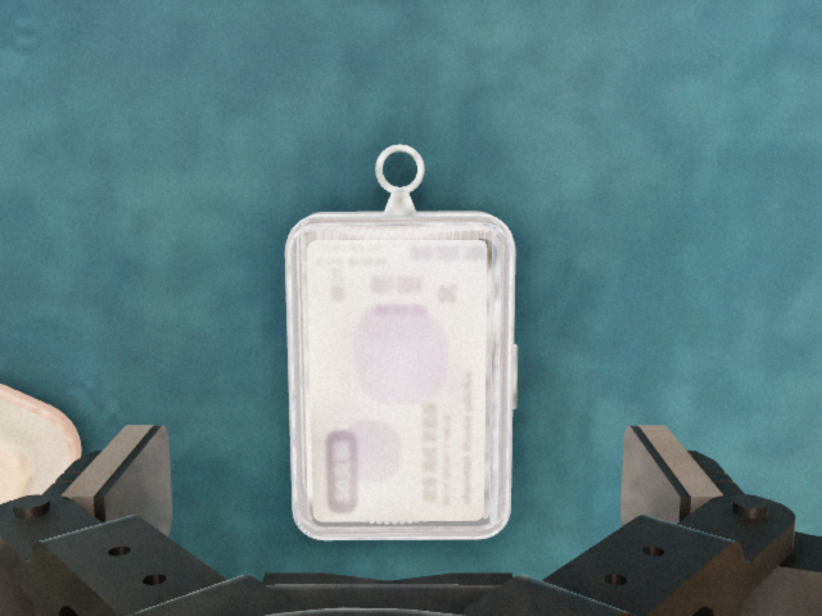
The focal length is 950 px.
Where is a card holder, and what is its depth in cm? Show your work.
Pixel: (412, 380)
Endpoints: (287, 346), (513, 340)
Apparent size = sqrt((513 - 287)^2 + (346 - 340)^2) = 226 px
Physical size ≈ 5.8 cm
Depth = focal length * physical size / apparent size = 950 * 5.8 / 226 = 24.4 cm
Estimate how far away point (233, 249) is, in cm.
26.5
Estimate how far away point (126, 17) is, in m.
0.253
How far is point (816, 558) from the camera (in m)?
0.130
